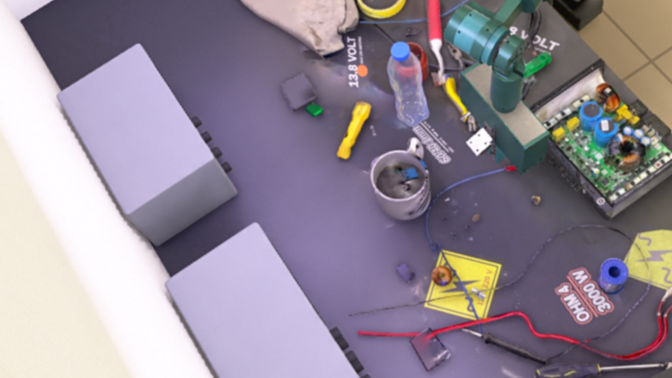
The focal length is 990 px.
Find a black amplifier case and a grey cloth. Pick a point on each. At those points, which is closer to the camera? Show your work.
Black amplifier case: at (610, 136), depth ≈ 152.8 cm
Grey cloth: at (294, 0), depth ≈ 177.5 cm
Depths: 152.8 < 177.5
Answer: black amplifier case
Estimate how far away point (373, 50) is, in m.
1.726
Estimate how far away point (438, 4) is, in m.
1.734
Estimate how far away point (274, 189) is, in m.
1.639
